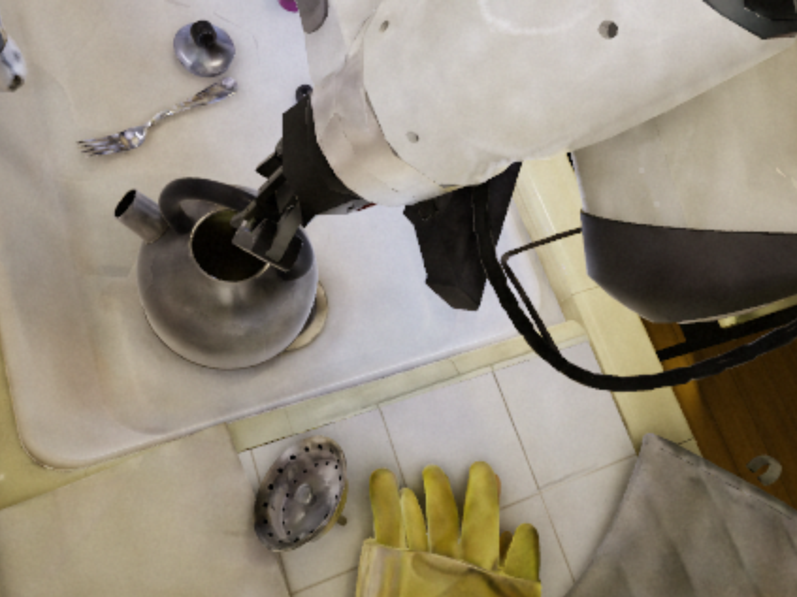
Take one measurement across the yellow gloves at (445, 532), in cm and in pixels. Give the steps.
Physical span ≈ 12.6 cm
Opposite edges: (375, 532), (536, 532)
Apparent span = 536 - 375 = 161 px
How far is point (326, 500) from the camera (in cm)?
40.8
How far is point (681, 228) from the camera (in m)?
0.23
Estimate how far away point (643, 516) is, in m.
0.47
